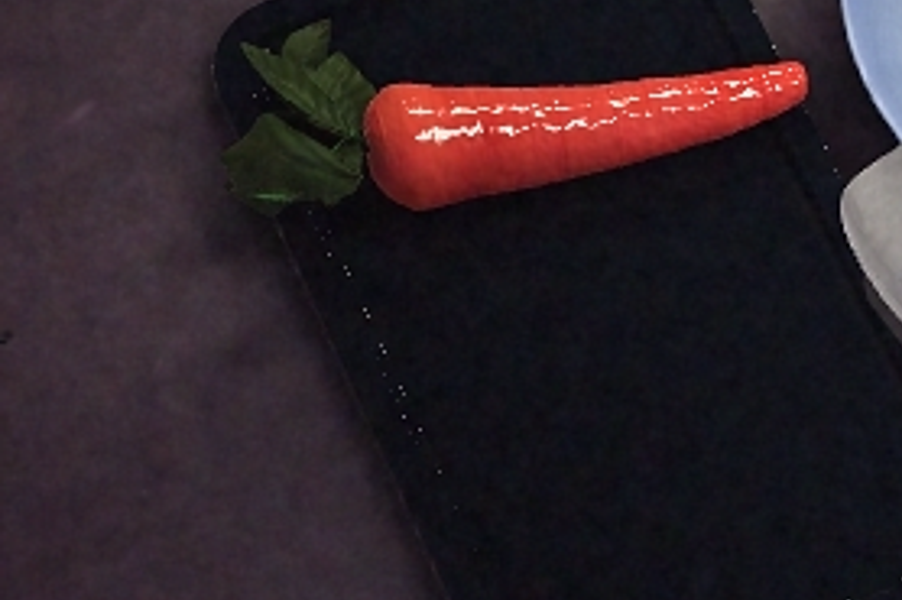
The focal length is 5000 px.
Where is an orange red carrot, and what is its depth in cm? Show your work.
Location: (491, 124)
Opposite edges: (257, 120), (804, 96)
Size in the image = sqrt((804 - 257)^2 + (120 - 96)^2) = 548 px
True size: about 16.6 cm
Distance from the camera = focal length * true size / size in the image = 5000 * 16.6 / 548 = 151.5 cm
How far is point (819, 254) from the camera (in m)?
1.524
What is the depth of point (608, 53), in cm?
155.4
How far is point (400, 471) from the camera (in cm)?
148.0
